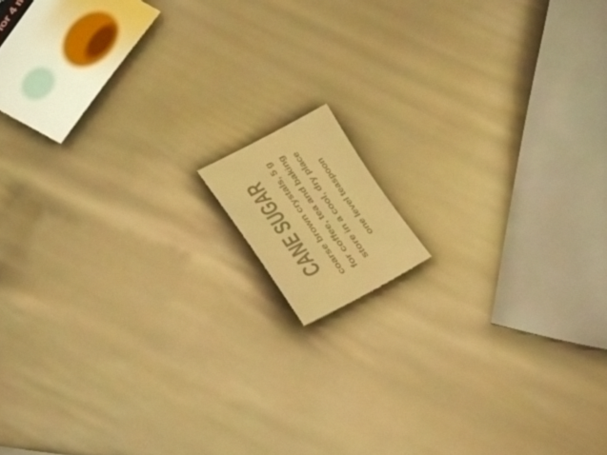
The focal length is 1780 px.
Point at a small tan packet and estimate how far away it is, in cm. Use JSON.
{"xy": [348, 235], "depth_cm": 52.4}
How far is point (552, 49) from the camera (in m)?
0.54
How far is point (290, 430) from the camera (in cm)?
50.5
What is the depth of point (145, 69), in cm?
55.8
